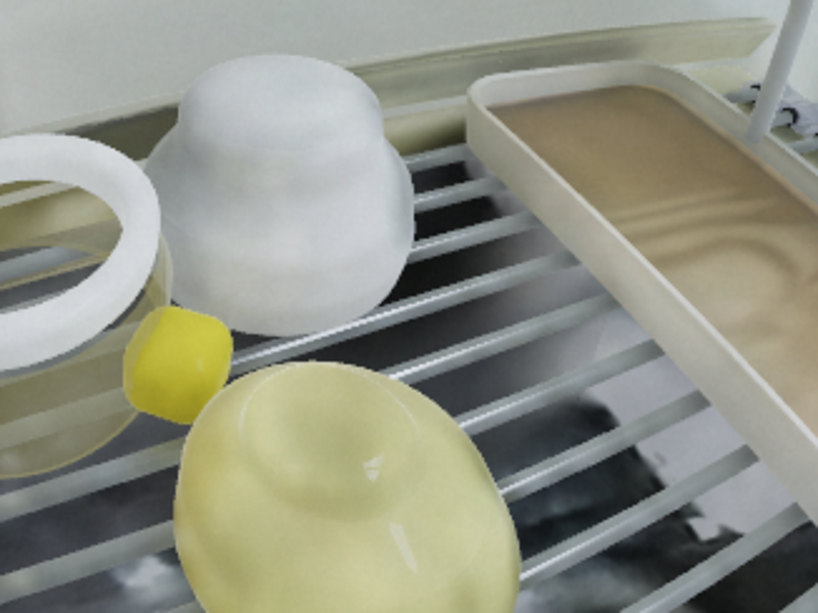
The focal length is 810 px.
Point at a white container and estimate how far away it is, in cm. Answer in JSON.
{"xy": [249, 164], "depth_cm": 17.4}
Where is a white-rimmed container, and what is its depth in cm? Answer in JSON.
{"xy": [94, 395], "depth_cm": 16.1}
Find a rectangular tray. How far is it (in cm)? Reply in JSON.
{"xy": [646, 189], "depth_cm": 23.9}
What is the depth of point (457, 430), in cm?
14.0
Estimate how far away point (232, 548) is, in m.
0.12
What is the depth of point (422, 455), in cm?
12.6
